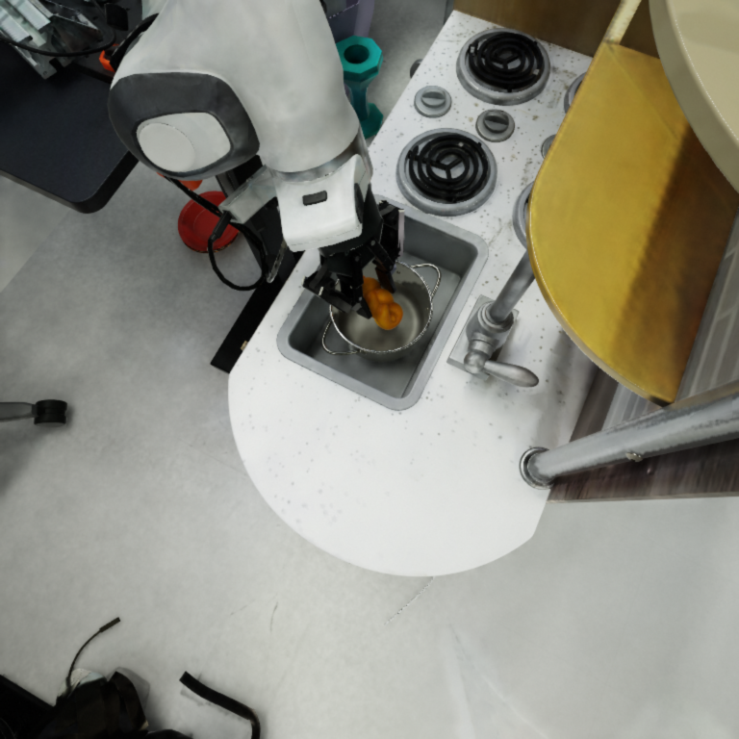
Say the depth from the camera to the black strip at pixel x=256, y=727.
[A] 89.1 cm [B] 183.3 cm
A
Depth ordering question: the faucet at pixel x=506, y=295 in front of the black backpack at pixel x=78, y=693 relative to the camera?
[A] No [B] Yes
B
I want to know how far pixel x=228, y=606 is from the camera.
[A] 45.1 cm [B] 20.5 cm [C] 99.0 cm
C
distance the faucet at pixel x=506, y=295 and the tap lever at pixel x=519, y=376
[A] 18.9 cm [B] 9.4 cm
B
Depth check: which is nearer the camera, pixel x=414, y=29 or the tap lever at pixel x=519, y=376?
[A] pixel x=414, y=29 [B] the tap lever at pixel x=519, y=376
B
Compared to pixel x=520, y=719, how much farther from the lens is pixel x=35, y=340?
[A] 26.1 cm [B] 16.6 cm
A
